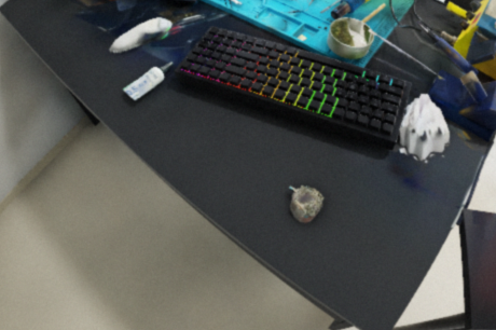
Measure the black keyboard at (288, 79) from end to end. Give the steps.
Real size ≈ 37.0 cm
Opposite edges: (193, 48), (403, 117)
Size in pixels = √((403 − 193)² + (117 − 48)²) = 221 px
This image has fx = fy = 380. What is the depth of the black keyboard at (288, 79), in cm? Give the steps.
Depth = focal length × real size ÷ size in pixels = 380 × 37.0 ÷ 221 = 63.6 cm
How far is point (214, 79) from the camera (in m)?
0.604
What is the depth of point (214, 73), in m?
0.601
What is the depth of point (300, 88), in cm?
58.5
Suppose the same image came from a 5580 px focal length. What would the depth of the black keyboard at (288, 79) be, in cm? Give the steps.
Depth = focal length × real size ÷ size in pixels = 5580 × 37.0 ÷ 221 = 934.2 cm
